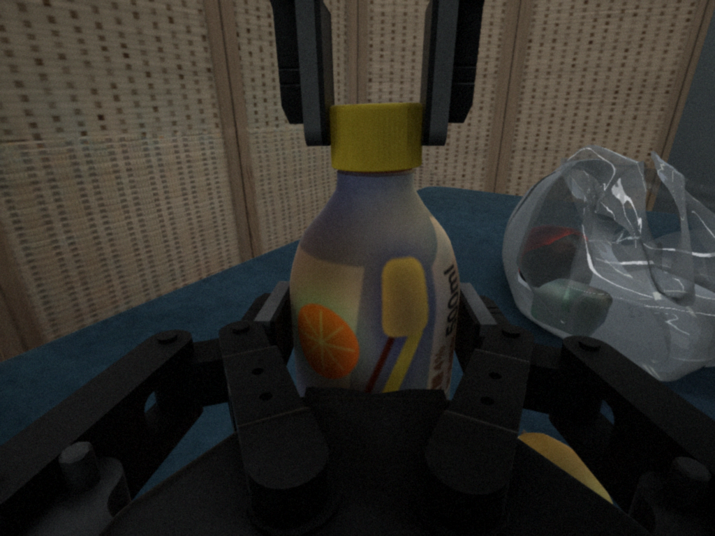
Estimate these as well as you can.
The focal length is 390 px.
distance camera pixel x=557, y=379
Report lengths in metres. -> Roughly 0.10 metres.
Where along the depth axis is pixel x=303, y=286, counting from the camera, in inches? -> About 5 inches.
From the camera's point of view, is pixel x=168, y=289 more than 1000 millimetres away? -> No
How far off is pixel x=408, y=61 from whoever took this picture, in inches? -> It's roughly 48 inches from the lens.
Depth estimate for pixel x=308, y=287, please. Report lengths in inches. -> 5 inches, roughly.
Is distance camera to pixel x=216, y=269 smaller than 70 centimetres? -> No
